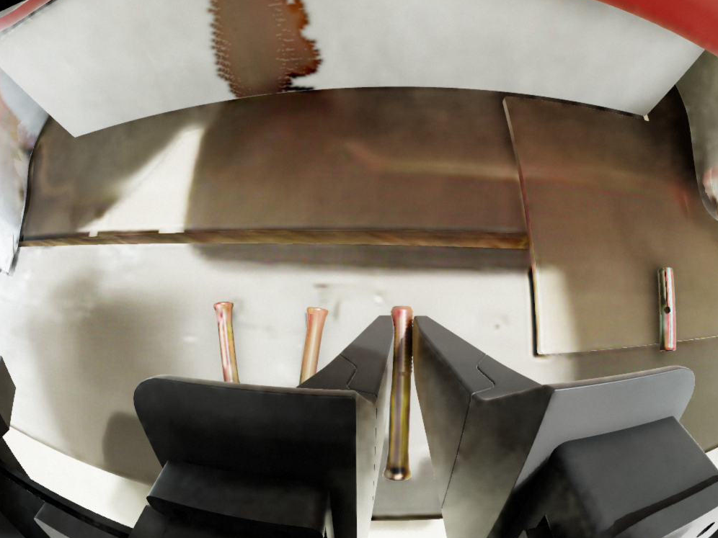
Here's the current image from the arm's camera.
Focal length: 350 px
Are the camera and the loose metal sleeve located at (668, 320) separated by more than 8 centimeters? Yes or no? yes
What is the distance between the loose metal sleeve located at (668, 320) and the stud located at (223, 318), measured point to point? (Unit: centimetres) 21.2 centimeters
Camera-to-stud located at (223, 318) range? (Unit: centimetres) 13.9 centimeters
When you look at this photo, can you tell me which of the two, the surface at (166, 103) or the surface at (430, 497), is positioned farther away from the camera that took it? the surface at (166, 103)
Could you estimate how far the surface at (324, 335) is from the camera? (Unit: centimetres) 14.4 centimeters
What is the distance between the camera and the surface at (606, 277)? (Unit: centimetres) 14.3 centimeters
